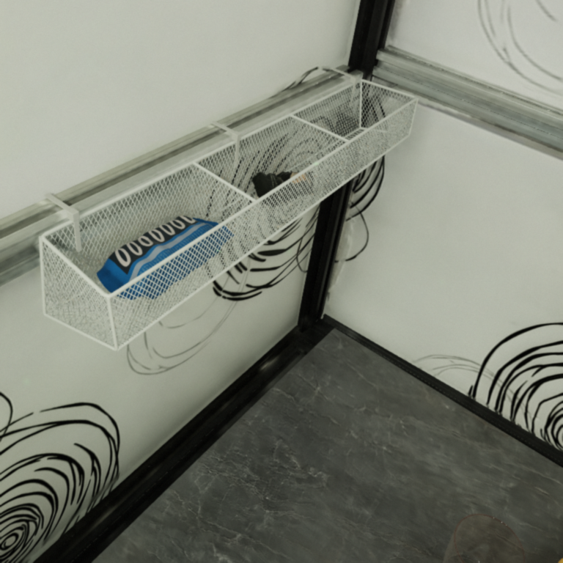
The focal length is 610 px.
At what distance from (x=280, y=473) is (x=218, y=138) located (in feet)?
1.384

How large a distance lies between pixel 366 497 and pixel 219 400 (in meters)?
0.257

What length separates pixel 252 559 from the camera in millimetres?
667

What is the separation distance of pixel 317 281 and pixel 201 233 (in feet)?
1.571

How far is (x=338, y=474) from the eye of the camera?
76.1 cm

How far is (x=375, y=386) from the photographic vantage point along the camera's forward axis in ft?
2.880

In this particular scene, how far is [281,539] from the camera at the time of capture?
68.8 centimetres

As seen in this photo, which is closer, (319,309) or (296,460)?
(296,460)

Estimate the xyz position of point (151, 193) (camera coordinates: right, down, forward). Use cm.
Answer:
(-11.0, -7.4, 51.1)

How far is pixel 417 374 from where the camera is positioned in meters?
0.944

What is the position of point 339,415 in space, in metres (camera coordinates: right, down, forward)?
(0.080, 0.183, 0.831)

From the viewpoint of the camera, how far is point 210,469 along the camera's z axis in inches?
29.25

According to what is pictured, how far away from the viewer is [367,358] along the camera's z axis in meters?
0.918

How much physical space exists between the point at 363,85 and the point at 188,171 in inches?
11.50

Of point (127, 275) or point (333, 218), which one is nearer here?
point (127, 275)

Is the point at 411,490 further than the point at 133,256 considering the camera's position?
Yes

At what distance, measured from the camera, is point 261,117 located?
23.37 inches

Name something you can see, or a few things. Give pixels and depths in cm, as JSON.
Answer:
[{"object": "white wire basket", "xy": [75, 215], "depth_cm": 43.4}]
